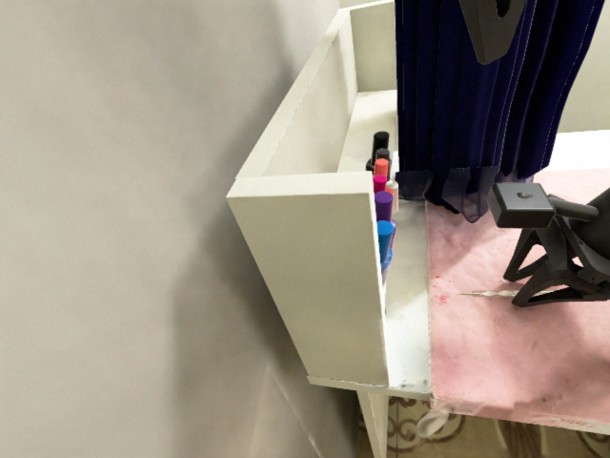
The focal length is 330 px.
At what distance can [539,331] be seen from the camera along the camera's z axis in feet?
1.15

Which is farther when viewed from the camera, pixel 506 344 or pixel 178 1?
pixel 506 344

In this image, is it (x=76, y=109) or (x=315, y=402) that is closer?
(x=76, y=109)

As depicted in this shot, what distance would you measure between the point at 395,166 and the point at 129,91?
51.3 cm

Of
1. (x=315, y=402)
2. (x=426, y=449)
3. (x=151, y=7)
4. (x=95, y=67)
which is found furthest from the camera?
(x=426, y=449)

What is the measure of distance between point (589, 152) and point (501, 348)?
40.8 centimetres

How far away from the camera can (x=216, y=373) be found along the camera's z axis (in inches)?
10.73

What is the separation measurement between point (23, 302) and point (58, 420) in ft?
0.19

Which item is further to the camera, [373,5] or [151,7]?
[373,5]

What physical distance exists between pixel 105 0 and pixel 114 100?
5.0 cm

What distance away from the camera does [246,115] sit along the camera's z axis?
0.32 m

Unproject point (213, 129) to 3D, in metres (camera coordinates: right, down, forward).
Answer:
(-0.074, -0.081, 0.269)

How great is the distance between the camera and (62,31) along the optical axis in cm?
15.1

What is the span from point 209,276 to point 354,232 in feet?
0.42

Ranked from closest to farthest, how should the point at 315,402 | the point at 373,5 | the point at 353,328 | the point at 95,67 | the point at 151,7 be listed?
1. the point at 95,67
2. the point at 151,7
3. the point at 353,328
4. the point at 373,5
5. the point at 315,402

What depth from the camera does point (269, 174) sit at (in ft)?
0.74

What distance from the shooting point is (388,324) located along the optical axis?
1.296 feet

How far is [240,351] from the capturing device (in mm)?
311

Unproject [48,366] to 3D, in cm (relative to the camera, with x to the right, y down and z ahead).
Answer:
(-11.2, 6.0, 14.5)

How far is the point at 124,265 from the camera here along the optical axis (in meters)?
0.18

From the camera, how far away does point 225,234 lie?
0.28 meters

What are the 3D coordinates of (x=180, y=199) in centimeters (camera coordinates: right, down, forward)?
(-8.6, -2.0, 22.9)

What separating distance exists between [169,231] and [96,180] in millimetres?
59
